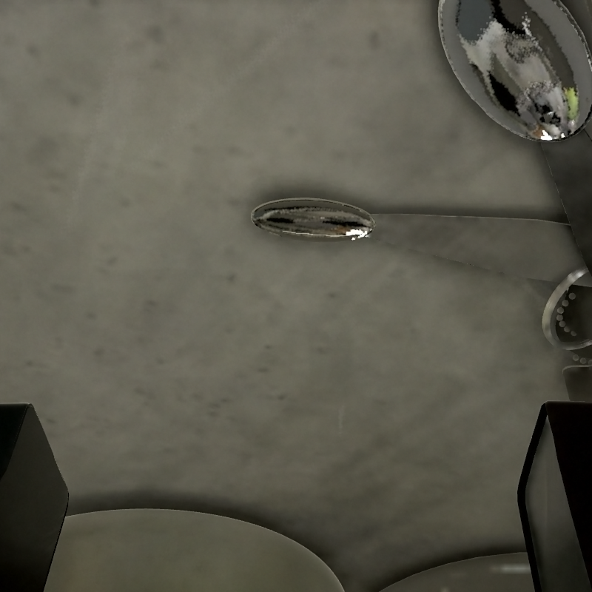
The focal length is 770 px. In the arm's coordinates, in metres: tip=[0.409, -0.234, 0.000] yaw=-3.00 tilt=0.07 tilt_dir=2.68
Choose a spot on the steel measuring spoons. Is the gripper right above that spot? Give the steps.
Steel measuring spoons: at (511, 78)
Spot straight below the gripper: (283, 90)
Error right in the image: about 0.047 m
Error up in the image: about 0.003 m
Image right, in the arm's axes = (cos(yaw), sin(yaw)) = (cos(-3.00), sin(-3.00)) = (-0.990, -0.141)
Image up, in the arm's axes = (-sin(yaw), cos(yaw)) = (0.141, -0.990)
Move = error right * image right + error up * image up = 0.047 * (-0.990, -0.141) + 0.003 * (0.141, -0.990) = (-0.046, -0.010) m
Target = tip + move = (0.409, -0.234) + (-0.046, -0.010) = (0.363, -0.244) m
Length of the move = sqrt((-0.046)^2 + (-0.010)^2) = 0.047 m
Lined up (within 0.02 m)? 0.047 >= 0.02, so no
